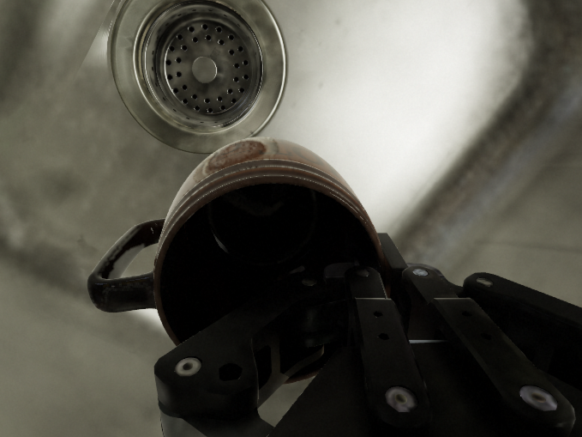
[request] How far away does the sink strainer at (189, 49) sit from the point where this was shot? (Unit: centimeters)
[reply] 28.4 centimeters
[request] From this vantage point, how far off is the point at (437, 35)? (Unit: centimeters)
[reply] 26.8 centimeters
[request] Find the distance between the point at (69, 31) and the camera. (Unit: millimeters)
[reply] 245 millimeters
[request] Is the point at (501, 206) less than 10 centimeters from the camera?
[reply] no
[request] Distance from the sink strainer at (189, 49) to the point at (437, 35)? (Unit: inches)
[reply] 7.0 inches
